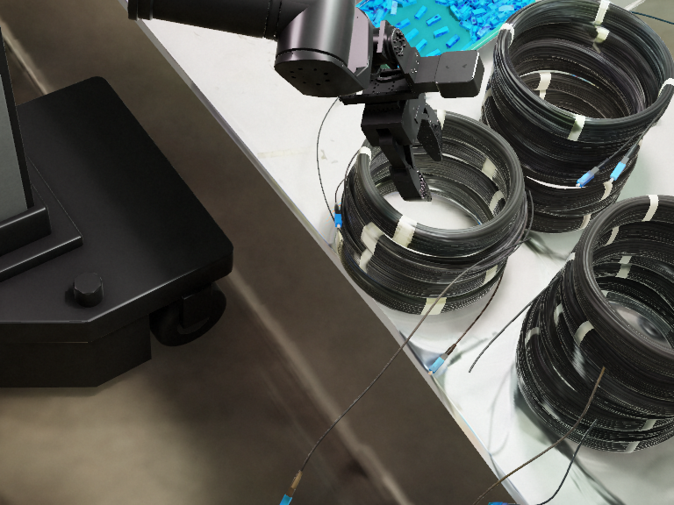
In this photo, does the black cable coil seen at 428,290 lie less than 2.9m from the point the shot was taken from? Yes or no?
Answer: yes
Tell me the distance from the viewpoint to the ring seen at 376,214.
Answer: 1.47m
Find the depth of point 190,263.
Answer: 2.12m
